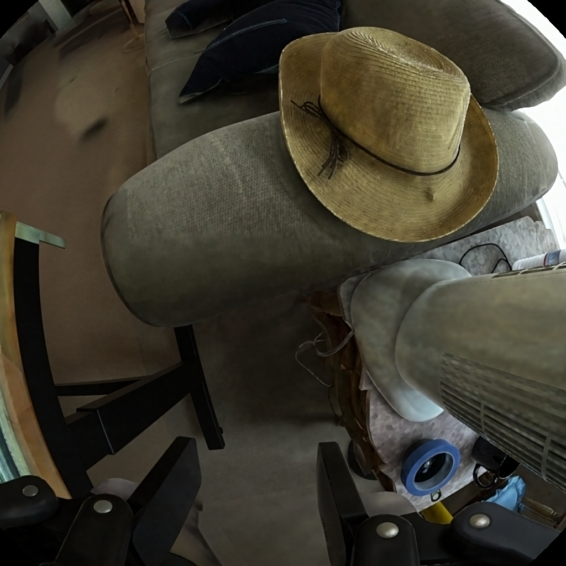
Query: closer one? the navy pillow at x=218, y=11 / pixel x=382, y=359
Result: Closer: pixel x=382, y=359
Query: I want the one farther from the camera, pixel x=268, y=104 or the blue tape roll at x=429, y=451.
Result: Pixel x=268, y=104 lies farther out.
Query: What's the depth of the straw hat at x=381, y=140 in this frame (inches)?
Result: Roughly 7.8 in.
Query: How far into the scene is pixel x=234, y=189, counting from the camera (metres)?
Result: It's 0.250 m away.
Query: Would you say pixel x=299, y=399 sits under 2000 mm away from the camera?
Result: Yep.
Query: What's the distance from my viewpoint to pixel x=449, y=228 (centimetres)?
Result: Its depth is about 24.1 cm.
